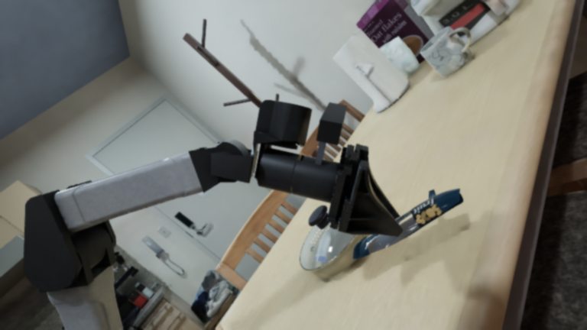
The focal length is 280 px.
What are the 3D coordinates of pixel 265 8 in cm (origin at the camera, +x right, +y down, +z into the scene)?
(-15.2, -85.7, 150.8)

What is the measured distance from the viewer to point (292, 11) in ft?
4.67

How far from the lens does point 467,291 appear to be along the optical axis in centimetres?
29.6

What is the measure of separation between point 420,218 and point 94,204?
1.385 ft

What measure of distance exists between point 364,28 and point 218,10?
39.73 inches

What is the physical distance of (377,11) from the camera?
1.12 metres

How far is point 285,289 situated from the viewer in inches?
25.33

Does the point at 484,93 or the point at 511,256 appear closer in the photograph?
the point at 511,256

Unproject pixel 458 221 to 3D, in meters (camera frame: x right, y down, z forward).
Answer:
(0.225, 0.076, 0.376)

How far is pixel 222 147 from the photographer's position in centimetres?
35.2

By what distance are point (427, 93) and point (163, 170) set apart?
30.61 inches

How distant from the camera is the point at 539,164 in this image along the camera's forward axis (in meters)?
0.42

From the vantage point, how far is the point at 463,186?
41.9 centimetres

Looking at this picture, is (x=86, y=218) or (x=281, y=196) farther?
(x=281, y=196)

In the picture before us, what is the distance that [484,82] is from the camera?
1.981ft

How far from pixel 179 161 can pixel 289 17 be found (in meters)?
1.36

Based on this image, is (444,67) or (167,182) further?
(444,67)
